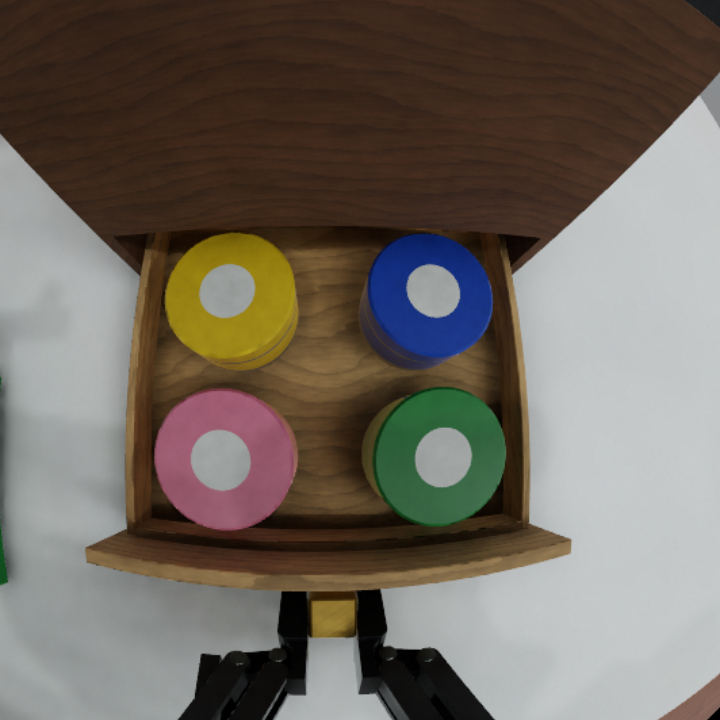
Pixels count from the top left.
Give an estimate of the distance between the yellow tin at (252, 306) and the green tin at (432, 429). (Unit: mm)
approx. 58 mm
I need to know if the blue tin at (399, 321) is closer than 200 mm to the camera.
yes
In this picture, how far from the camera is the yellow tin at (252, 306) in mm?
approx. 98 mm
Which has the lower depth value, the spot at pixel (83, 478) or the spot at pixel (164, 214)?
the spot at pixel (164, 214)
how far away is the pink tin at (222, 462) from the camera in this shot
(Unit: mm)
approx. 90 mm
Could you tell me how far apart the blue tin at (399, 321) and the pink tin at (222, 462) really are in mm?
approx. 60 mm
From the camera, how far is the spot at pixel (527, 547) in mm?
approx. 91 mm
